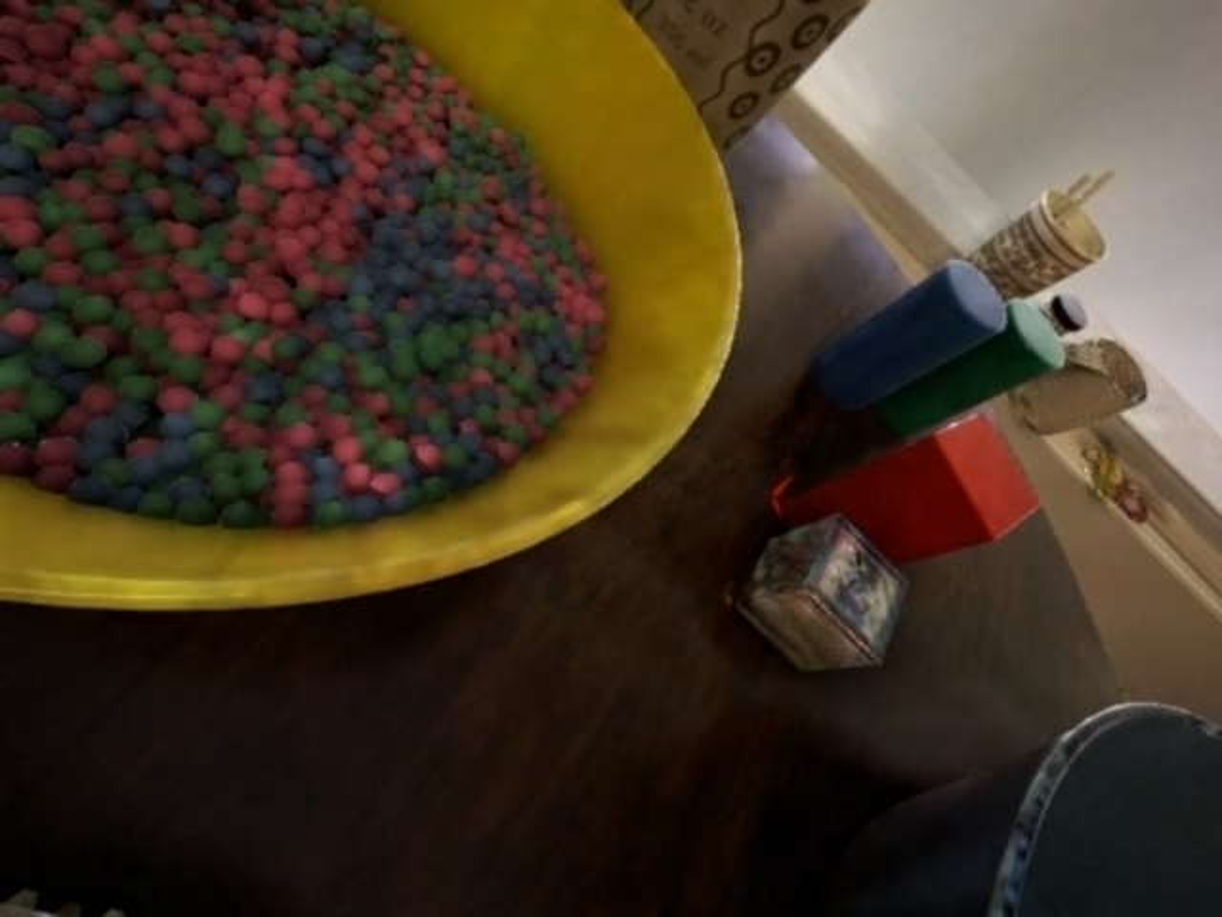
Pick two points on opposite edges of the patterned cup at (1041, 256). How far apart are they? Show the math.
Real size: about 7.8 cm
Edges: (1012, 221), (1061, 280)
Size in the image = sqrt((1061 - 1012)^2 + (280 - 221)^2) = 77 px
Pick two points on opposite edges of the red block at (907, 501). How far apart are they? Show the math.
Real size: about 3.0 cm
Edges: (886, 454), (933, 557)
Size in the image = sqrt((933 - 886)^2 + (557 - 454)^2) = 113 px
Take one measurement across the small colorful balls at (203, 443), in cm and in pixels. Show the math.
Real size: about 1.9 cm
Edges: (162, 420), (272, 482)
Size in the image = sqrt((272 - 162)^2 + (482 - 420)^2) = 126 px
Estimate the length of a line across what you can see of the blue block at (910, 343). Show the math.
Real size: about 2.7 cm
Edges: (886, 307), (928, 370)
Size in the image = sqrt((928 - 886)^2 + (370 - 307)^2) = 76 px
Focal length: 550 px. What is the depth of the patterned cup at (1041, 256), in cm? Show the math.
Depth = focal length * real size / size in the image = 550 * 7.8 / 77 = 55.7 cm
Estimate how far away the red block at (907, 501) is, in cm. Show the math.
Depth = focal length * real size / size in the image = 550 * 3.0 / 113 = 14.6 cm
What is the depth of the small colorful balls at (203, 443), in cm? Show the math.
Depth = focal length * real size / size in the image = 550 * 1.9 / 126 = 8.3 cm
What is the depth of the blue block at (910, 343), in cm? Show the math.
Depth = focal length * real size / size in the image = 550 * 2.7 / 76 = 19.5 cm
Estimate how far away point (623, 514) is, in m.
0.160
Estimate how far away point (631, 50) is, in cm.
14.0
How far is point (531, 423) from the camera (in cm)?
11.6
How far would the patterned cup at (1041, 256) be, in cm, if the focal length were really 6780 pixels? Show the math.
Depth = focal length * real size / size in the image = 6780 * 7.8 / 77 = 686.8 cm
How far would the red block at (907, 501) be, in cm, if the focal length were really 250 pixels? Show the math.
Depth = focal length * real size / size in the image = 250 * 3.0 / 113 = 6.6 cm
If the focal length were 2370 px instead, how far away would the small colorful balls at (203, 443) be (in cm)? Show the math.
Depth = focal length * real size / size in the image = 2370 * 1.9 / 126 = 35.7 cm
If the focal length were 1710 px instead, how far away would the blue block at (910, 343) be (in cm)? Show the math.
Depth = focal length * real size / size in the image = 1710 * 2.7 / 76 = 60.8 cm
